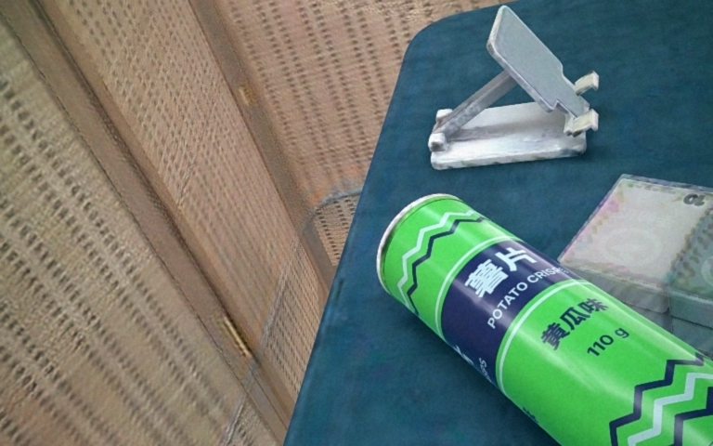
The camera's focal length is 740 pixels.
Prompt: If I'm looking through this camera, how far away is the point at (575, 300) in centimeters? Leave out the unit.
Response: 31.8

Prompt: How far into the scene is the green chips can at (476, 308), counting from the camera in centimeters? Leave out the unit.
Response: 34.1

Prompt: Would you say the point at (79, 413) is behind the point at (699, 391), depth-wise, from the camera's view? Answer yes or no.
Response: Yes

